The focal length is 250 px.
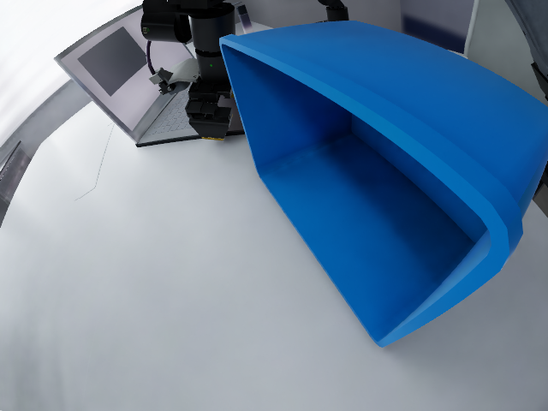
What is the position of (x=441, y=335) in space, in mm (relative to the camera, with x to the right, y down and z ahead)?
(144, 112, 165)

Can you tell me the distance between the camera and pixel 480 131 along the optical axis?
0.219 feet

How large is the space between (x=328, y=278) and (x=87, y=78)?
1.734 ft

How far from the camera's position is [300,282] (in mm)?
230

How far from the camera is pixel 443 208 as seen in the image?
226 millimetres

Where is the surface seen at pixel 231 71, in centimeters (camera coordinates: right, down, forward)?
(-4.0, -12.5, 21.2)

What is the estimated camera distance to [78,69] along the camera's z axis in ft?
1.08

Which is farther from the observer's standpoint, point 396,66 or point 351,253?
point 351,253

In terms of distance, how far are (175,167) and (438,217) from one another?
1.231ft

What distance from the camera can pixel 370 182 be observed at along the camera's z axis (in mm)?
270

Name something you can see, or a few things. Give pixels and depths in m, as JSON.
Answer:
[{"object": "blue crate", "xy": [402, 244], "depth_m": 0.219}]

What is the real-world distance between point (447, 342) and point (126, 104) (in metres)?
0.62

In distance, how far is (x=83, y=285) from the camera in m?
0.29

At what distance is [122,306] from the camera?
257 mm

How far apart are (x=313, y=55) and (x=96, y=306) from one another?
1.217 feet

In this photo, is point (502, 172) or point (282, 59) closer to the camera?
point (502, 172)

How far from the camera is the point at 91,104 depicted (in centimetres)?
88.9

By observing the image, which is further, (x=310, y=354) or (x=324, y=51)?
(x=310, y=354)
